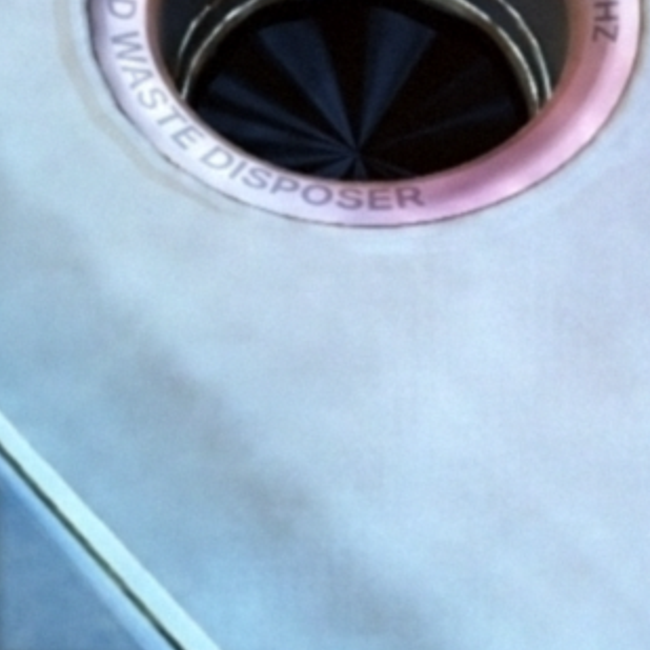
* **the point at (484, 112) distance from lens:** 918mm
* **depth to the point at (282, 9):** 925mm
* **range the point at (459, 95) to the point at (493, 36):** 15mm
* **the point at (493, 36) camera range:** 917mm
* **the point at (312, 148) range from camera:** 913mm
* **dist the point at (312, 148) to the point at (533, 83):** 50mm
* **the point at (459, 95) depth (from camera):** 919mm
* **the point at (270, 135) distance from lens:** 913mm
